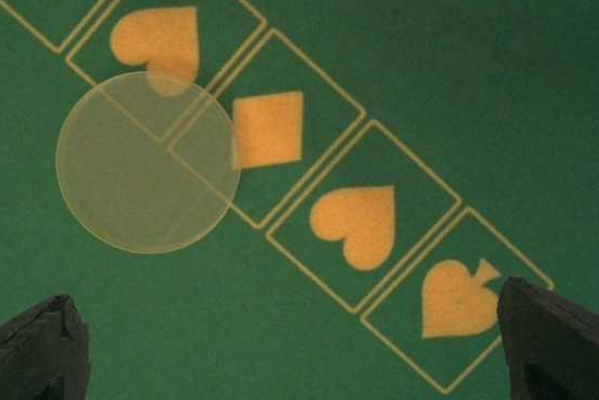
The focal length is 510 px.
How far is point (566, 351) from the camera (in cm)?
7.1
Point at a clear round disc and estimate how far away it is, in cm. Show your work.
Location: (133, 171)
Edge pixels: (55, 162), (241, 162)
Size in the image = 241 - 55 = 186 px
Physical size ≈ 6.0 cm
Depth = focal length · physical size / size in the image = 510 · 6.0 / 186 = 16.5 cm
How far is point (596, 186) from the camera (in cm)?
17.5
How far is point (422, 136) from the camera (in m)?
0.173
